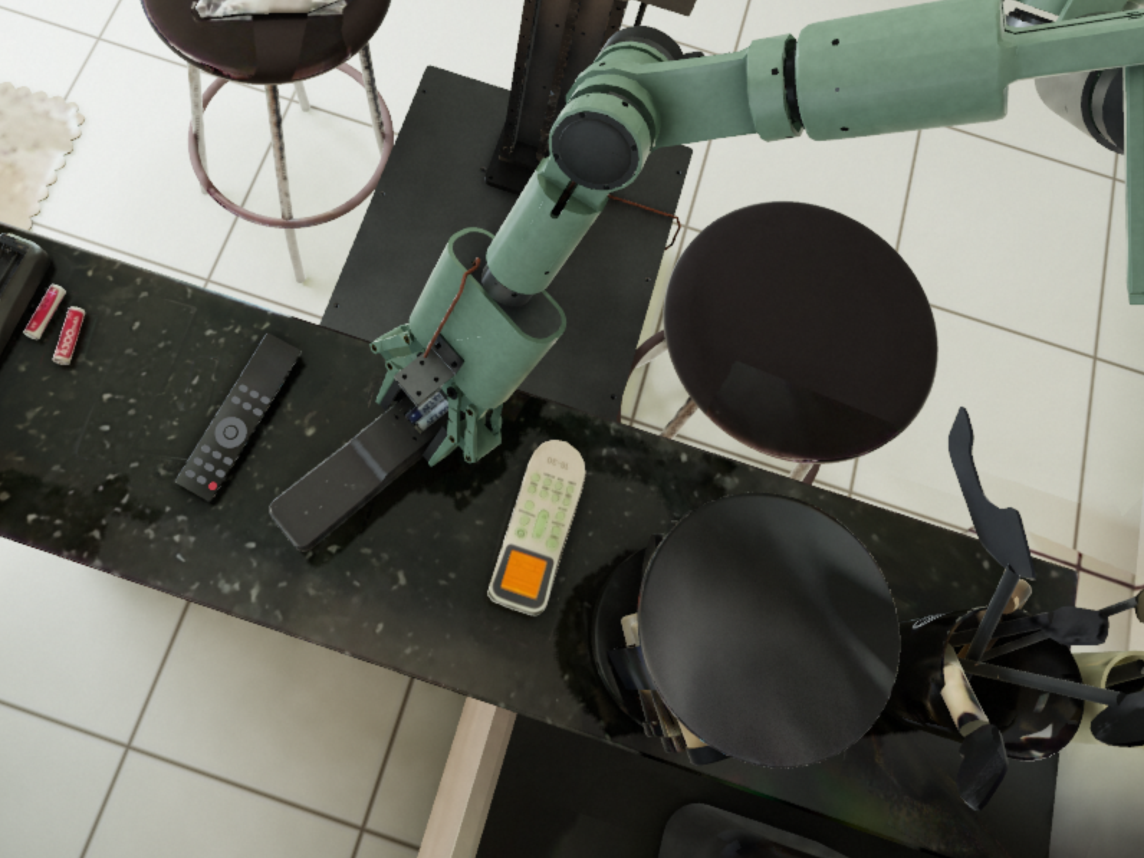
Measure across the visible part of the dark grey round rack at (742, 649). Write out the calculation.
True span ≈ 16.8 cm
Edge pixels: (709, 745), (796, 498)
Span in the image = √((796 − 709)² + (745 − 498)²) = 262 px
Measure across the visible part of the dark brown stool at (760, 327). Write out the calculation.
True span ≈ 38.8 cm
Edge pixels: (665, 296), (933, 383)
Span in the image = √((933 − 665)² + (383 − 296)²) = 282 px
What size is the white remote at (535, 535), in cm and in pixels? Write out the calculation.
True span ≈ 14.6 cm
Edge pixels: (513, 609), (565, 441)
Span in the image = √((565 − 513)² + (609 − 441)²) = 176 px
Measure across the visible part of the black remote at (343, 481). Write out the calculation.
True span ≈ 13.3 cm
Edge pixels: (283, 531), (415, 424)
Span in the image = √((415 − 283)² + (531 − 424)²) = 170 px
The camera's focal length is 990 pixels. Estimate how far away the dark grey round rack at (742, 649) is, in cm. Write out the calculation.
Distance from the camera = focal length × true span ÷ span in the image = 990 × 16.8 ÷ 262 = 63.5 cm
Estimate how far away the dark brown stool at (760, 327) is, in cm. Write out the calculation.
Distance from the camera = focal length × true span ÷ span in the image = 990 × 38.8 ÷ 282 = 136.2 cm
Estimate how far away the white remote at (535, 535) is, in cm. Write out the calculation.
Distance from the camera = focal length × true span ÷ span in the image = 990 × 14.6 ÷ 176 = 82.1 cm
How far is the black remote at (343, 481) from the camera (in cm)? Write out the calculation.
Distance from the camera = focal length × true span ÷ span in the image = 990 × 13.3 ÷ 170 = 77.5 cm
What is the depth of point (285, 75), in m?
1.486
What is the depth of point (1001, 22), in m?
0.465
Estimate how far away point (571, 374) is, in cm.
169.2
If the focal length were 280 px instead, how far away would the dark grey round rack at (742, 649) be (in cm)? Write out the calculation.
Distance from the camera = focal length × true span ÷ span in the image = 280 × 16.8 ÷ 262 = 18.0 cm
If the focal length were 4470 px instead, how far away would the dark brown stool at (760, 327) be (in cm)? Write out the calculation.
Distance from the camera = focal length × true span ÷ span in the image = 4470 × 38.8 ÷ 282 = 615.0 cm
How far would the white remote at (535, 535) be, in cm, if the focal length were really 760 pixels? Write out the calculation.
Distance from the camera = focal length × true span ÷ span in the image = 760 × 14.6 ÷ 176 = 63.0 cm
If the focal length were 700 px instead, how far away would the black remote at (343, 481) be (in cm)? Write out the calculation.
Distance from the camera = focal length × true span ÷ span in the image = 700 × 13.3 ÷ 170 = 54.8 cm
